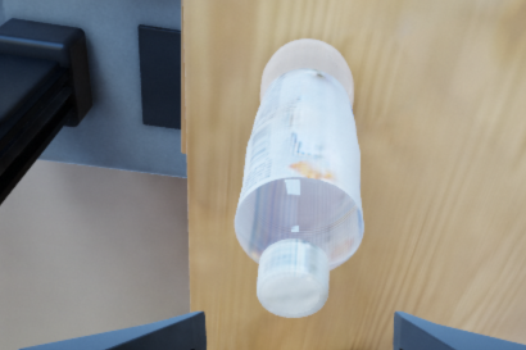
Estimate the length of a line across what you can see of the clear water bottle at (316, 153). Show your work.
Real size ≈ 5.9 cm
Edges: (246, 147), (360, 158)
Apparent size = √((360 - 246)² + (158 - 147)²) = 115 px
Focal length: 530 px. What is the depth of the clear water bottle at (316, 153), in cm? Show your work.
Distance = focal length × real size / apparent size = 530 × 5.9 / 115 = 27.2 cm
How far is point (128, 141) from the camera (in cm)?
106.5
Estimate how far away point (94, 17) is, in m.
0.918
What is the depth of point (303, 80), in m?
0.306
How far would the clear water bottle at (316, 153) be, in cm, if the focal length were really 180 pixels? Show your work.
Distance = focal length × real size / apparent size = 180 × 5.9 / 115 = 9.2 cm
